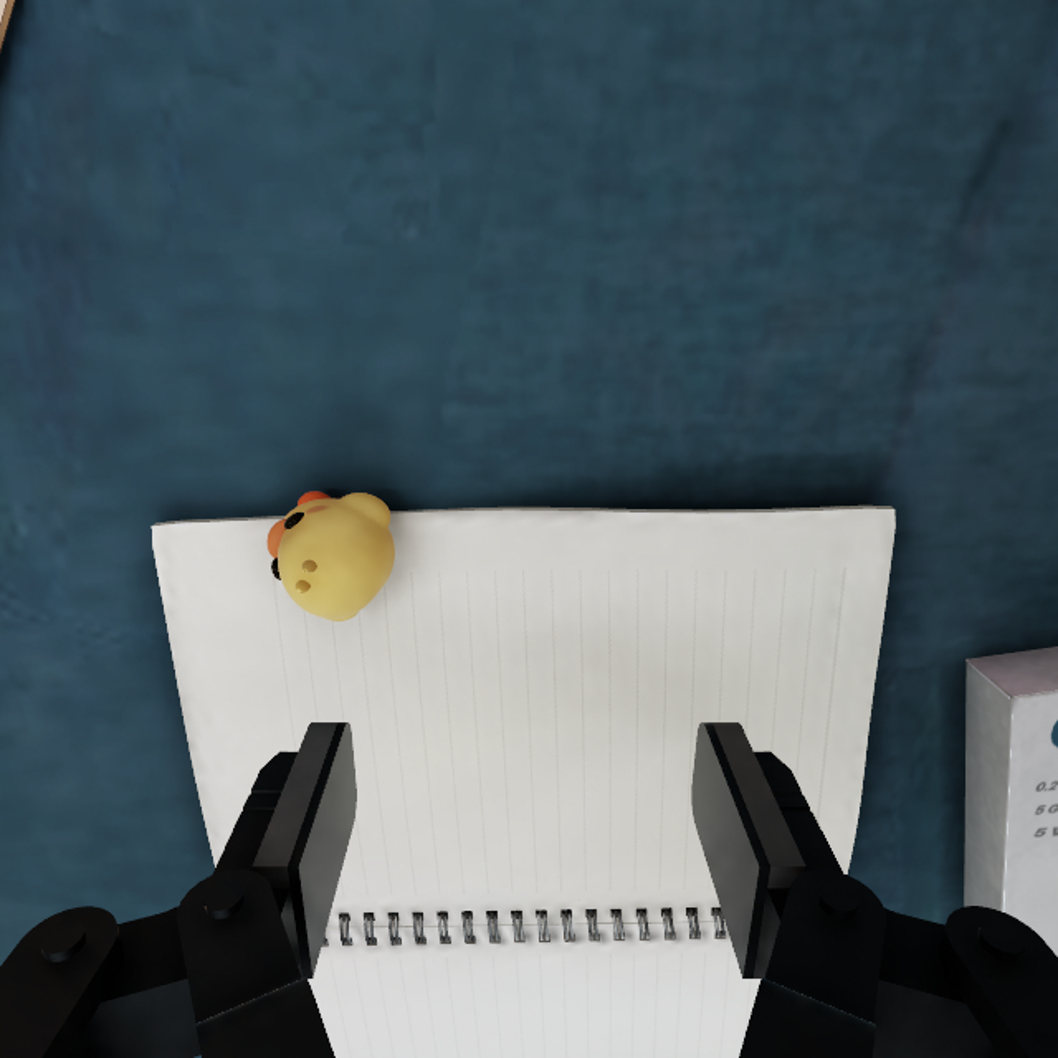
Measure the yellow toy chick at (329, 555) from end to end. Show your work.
Actual size ≈ 3.4 cm
Opposite edges: (291, 596), (381, 500)
Size in pixels = √((381 - 291)² + (596 - 500)²) = 132 px
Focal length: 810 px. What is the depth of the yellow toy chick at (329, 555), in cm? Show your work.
Distance = focal length × actual size / size in pixels = 810 × 3.4 / 132 = 20.9 cm
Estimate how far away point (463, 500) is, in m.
0.229
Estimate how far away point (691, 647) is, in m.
0.231
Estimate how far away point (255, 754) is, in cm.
24.9
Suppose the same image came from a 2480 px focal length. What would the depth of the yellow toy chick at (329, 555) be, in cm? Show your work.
Distance = focal length × actual size / size in pixels = 2480 × 3.4 / 132 = 63.9 cm
